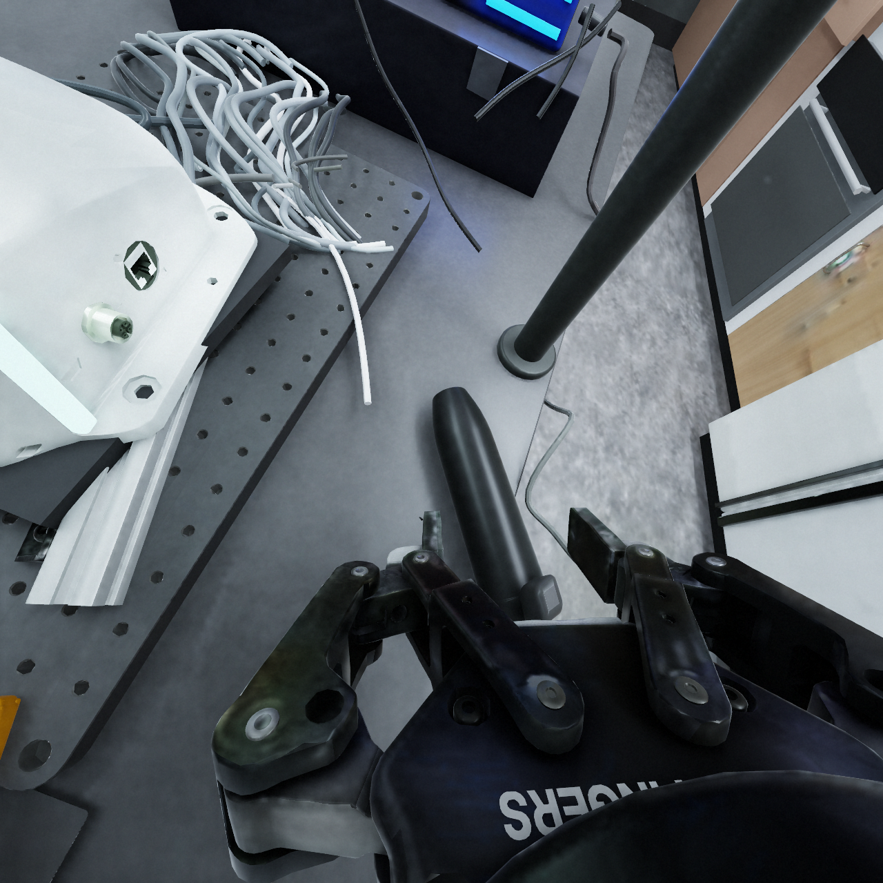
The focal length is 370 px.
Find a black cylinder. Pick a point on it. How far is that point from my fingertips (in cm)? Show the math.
Where the fingertips would meet: at (502, 527), depth ≈ 16.8 cm
Black cylinder: at (481, 486), depth ≈ 22.4 cm
Ahead = object depth − fingertip depth = 22.4 − 16.8 = 5.6 cm
Right of the fingertips ≈ -0.3 cm
Down from the fingertips ≈ -1.1 cm
Distance = √(ahead² + right² + down²) = √(5.6² + (-0.3)² + (-1.1)²) = 5.7 cm
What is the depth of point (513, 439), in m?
0.29
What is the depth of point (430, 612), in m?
0.10
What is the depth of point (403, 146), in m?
0.39
